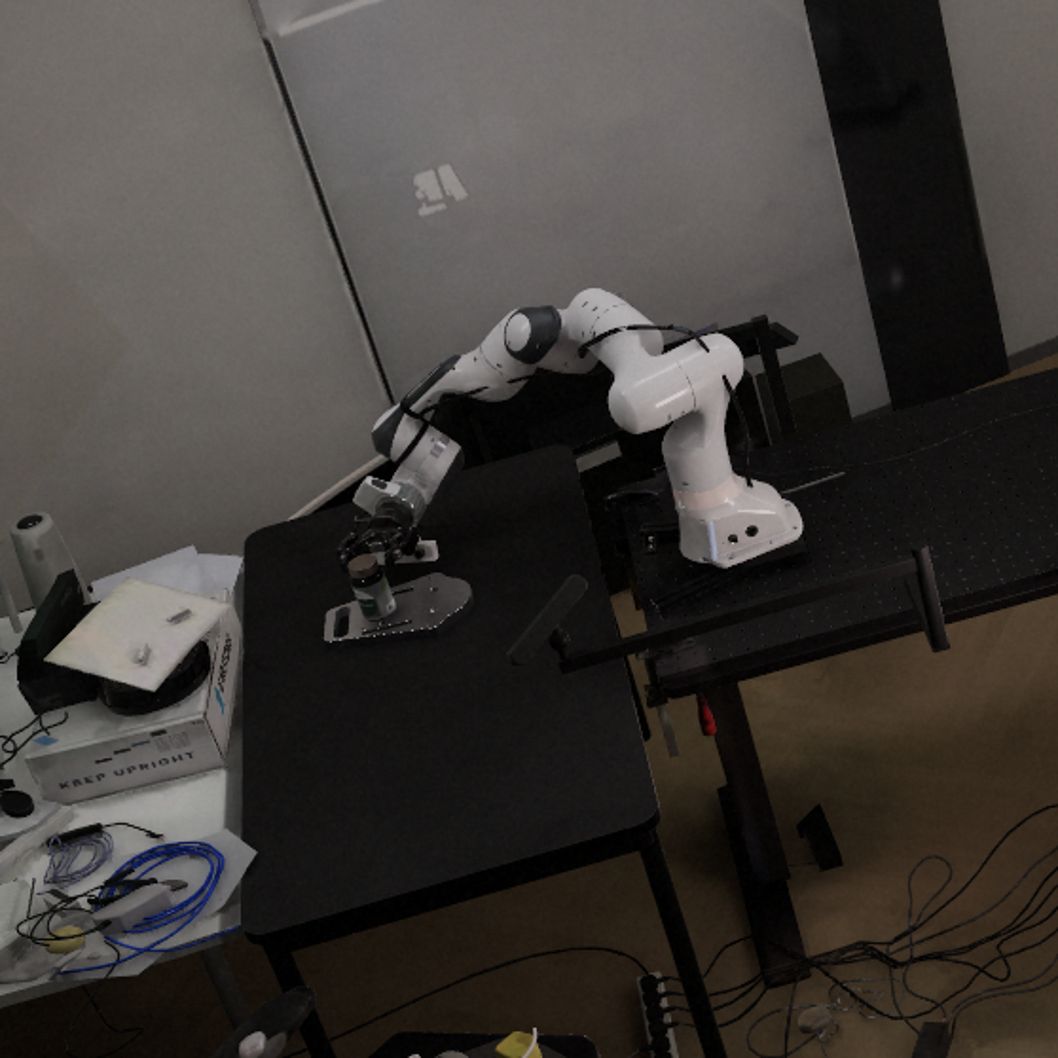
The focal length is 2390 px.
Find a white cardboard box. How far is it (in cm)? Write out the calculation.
Position in the image: (103, 753)
Edges: (39, 793), (236, 682)
Span in the image = sqrt((236 - 39)^2 + (793 - 682)^2) = 226 px
Physical span: about 40.5 cm
Distance from the camera = focal length * physical span / span in the image = 2390 * 40.5 / 226 = 428.3 cm
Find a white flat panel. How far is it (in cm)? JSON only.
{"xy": [145, 611], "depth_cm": 436.3}
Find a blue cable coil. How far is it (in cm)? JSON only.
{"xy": [188, 848], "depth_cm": 405.8}
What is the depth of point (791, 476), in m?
4.513
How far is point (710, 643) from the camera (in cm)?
412.0
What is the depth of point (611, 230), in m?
5.664
